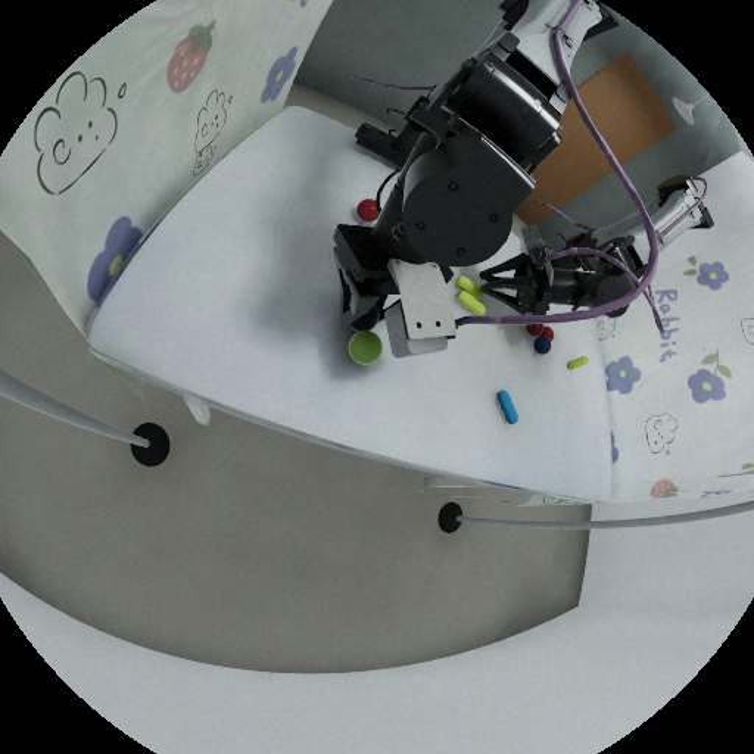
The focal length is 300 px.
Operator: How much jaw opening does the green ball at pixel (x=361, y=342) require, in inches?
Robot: roughly 1.3 in
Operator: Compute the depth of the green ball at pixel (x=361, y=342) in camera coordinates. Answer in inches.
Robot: roughly 11.7 in
